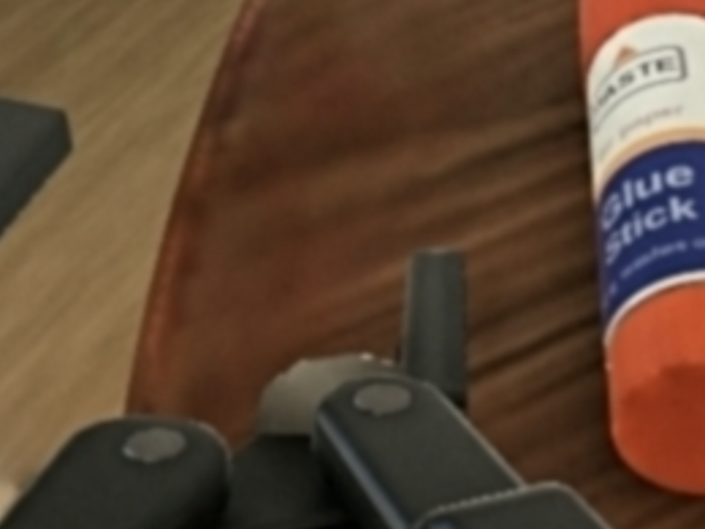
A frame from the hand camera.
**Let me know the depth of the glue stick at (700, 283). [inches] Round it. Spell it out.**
Seven inches

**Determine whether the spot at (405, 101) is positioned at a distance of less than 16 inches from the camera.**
Yes

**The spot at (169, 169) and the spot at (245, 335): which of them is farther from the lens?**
The spot at (169, 169)

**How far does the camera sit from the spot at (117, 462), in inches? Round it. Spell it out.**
Four inches

